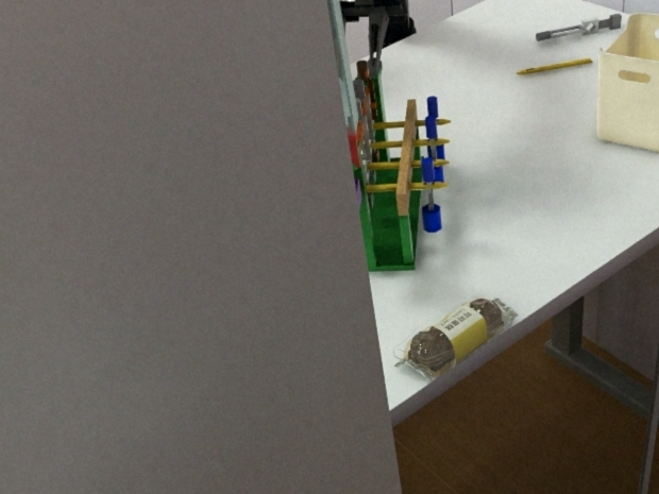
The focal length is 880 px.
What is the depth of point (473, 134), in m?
1.161
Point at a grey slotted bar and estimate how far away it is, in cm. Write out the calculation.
Location: (613, 24)
Edges: (535, 37), (621, 20)
Apparent size = sqrt((621 - 535)^2 + (37 - 20)^2) = 88 px
Actual size ≈ 13.6 cm
Distance = focal length * actual size / apparent size = 880 * 13.6 / 88 = 136.0 cm
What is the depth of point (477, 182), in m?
1.076
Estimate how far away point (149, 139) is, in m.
0.521
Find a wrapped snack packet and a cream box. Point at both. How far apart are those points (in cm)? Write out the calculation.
Wrapped snack packet: pixel (495, 317), depth ≈ 85.6 cm
Cream box: pixel (646, 106), depth ≈ 103.7 cm
Gap across the image ≈ 32.4 cm
Depth gap = 103.7 - 85.6 = 18.1 cm
Straight-line distance = sqrt(gap across the image^2 + depth gap^2) = sqrt(32.4^2 + 18.1^2) = 37.1 cm
